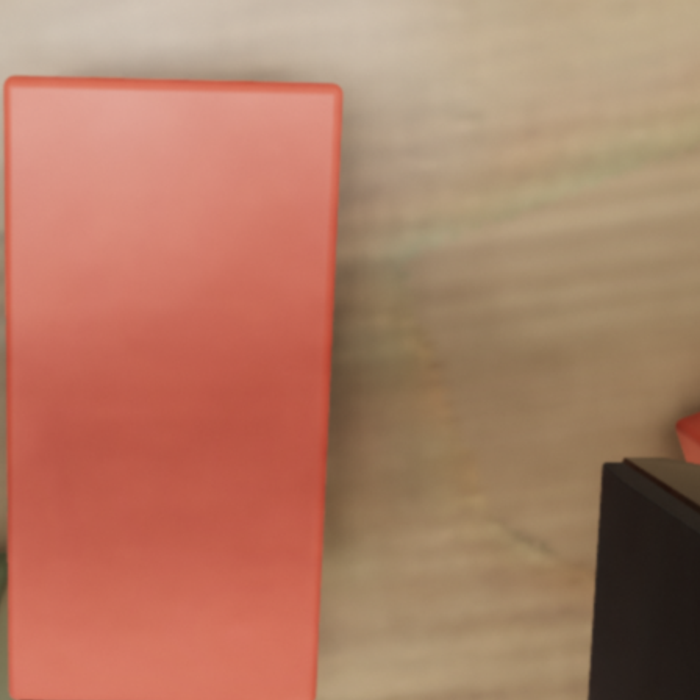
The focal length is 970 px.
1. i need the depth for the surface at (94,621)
3.7 in
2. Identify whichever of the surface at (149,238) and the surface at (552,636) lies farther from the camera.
the surface at (552,636)
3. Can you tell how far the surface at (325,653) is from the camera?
5.2 in
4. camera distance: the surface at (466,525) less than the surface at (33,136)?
no
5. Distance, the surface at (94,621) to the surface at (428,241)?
2.3 in
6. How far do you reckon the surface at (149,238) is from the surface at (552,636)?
3.2 in
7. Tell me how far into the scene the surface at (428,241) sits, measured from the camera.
4.7 in
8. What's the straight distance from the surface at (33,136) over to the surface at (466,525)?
3.0 in
